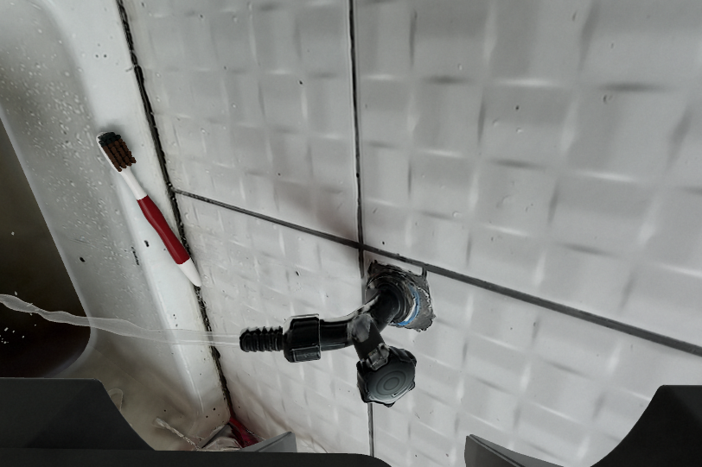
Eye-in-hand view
Teleop check — nudging the hand 20 cm forward, would it still be short of the black wall tap @ (388, 303)?
nope
Tell me the sideways offset of the black wall tap @ (388, 303) relative to the end effector. Use cm.
right 0.4 cm
After going 6 cm forward, am I still short of the black tap fixture @ (380, 388)?
nope
